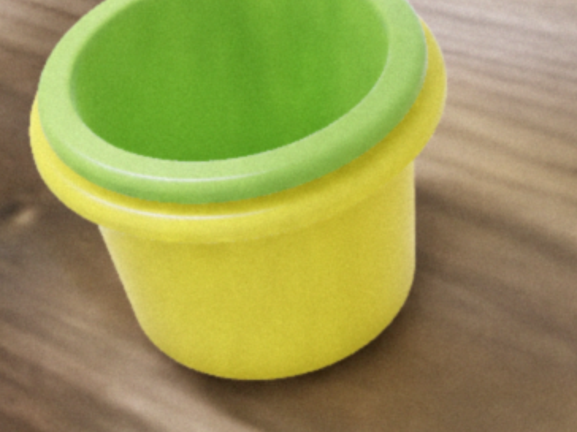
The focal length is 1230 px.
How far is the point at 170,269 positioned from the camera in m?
0.155

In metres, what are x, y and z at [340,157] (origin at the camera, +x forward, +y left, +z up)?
(0.141, -0.006, 0.007)

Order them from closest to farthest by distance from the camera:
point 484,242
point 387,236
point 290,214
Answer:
point 290,214 → point 387,236 → point 484,242

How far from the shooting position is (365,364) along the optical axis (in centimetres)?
16.9

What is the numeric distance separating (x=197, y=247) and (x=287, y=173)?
17mm

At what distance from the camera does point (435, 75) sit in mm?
155

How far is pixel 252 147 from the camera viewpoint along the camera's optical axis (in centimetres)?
19.2

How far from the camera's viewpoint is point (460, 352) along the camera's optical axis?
16.9cm

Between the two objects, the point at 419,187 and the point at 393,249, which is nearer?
the point at 393,249

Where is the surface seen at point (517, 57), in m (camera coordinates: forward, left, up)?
(0.216, -0.040, 0.028)

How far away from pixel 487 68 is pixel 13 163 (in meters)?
0.084

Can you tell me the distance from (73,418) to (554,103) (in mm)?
95

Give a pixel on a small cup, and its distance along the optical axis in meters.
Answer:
(154,83), 0.178 meters

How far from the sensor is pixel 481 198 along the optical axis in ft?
0.625

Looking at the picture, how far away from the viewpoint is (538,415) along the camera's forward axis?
0.159m

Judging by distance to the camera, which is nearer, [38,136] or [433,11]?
[38,136]

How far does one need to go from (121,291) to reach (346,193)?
0.056 m

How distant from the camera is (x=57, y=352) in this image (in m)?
0.179
